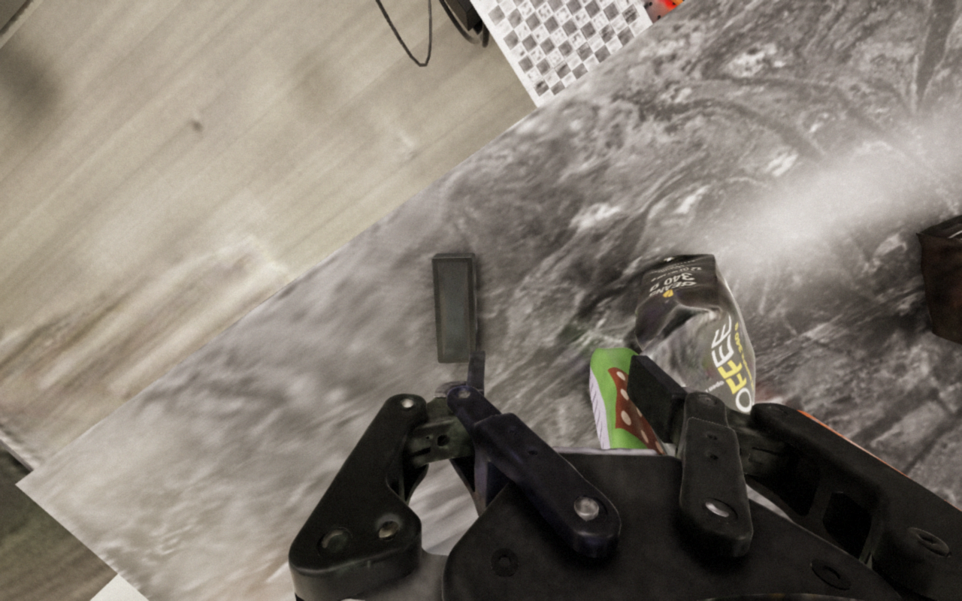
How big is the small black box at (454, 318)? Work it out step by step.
Actual size ≈ 12.2 cm
Edge pixels: (453, 253), (456, 362)
Size in the image = √((456 − 453)² + (362 − 253)²) = 109 px
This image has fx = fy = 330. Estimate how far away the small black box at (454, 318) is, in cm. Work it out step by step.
Distance = focal length × actual size ÷ size in the image = 330 × 12.2 ÷ 109 = 36.9 cm
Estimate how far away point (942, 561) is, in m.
0.060
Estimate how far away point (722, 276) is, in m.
0.290
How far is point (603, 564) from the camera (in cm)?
6.2
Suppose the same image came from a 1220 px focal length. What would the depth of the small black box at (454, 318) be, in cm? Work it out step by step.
Distance = focal length × actual size ÷ size in the image = 1220 × 12.2 ÷ 109 = 136.6 cm
